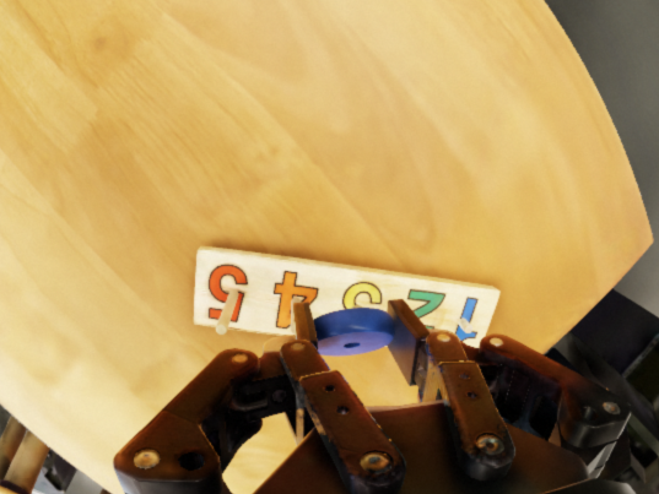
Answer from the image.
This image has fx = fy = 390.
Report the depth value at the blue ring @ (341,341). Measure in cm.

15.3cm

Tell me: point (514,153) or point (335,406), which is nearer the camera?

Point (335,406)

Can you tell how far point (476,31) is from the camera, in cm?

22.5cm

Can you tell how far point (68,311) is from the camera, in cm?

24.7cm

